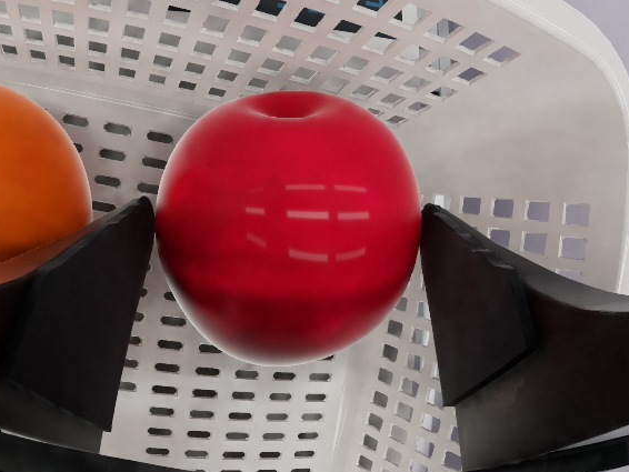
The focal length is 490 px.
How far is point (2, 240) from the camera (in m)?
0.093
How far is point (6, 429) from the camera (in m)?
0.070
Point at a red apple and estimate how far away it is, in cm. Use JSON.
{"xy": [295, 241], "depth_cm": 10.5}
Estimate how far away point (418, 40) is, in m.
0.123
